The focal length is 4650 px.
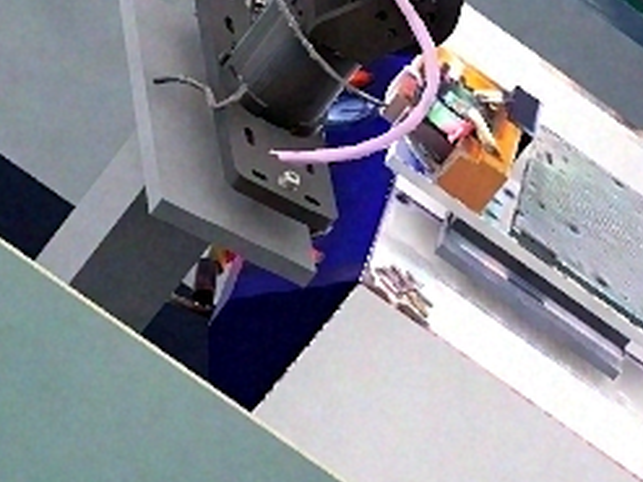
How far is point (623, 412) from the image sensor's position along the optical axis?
286.1 cm

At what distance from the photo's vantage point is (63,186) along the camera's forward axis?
405.3cm

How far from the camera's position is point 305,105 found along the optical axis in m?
2.600

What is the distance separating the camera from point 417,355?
9.175ft

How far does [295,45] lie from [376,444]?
1.122ft

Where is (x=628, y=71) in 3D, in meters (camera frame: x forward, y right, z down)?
(3.914, 0.259, -0.143)

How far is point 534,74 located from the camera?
120.04 inches

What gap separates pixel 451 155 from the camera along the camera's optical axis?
112.33 inches

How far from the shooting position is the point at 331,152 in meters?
2.455

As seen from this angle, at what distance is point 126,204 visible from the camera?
2.635 metres

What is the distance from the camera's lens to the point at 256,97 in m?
2.598

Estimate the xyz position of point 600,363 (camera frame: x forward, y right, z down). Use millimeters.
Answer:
(2856, 171, 75)

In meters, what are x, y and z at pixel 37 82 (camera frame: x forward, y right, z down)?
(4.014, -0.245, -0.137)

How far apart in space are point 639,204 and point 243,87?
0.477 m
